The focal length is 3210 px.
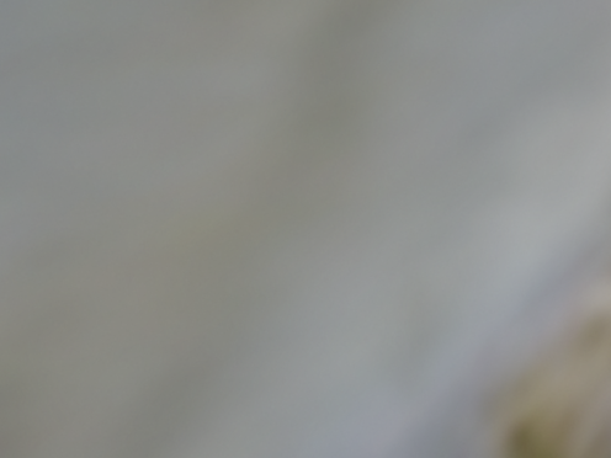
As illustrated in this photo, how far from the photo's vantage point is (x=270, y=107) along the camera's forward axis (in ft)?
0.891

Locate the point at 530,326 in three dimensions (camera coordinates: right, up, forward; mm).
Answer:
(22, -9, 310)

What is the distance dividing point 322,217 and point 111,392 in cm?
2.6

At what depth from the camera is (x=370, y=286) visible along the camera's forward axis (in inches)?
11.36

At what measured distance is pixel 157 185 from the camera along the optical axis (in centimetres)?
26.5

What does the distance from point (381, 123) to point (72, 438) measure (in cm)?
4.1

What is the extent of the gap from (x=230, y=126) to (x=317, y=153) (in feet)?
0.038

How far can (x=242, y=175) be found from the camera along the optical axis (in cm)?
27.2

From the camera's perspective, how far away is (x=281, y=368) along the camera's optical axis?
0.283 m

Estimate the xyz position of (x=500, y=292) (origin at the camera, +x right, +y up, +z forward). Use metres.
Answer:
(0.018, -0.006, 0.304)

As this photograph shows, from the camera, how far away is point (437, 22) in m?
0.284

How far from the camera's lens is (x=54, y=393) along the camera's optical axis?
0.263 meters

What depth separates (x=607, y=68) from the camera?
30.5 cm

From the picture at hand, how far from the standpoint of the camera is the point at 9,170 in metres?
0.253

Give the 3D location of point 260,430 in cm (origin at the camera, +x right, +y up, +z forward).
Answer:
(-0.4, -1.8, 28.4)

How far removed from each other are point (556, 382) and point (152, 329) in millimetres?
61

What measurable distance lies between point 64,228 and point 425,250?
0.150 ft
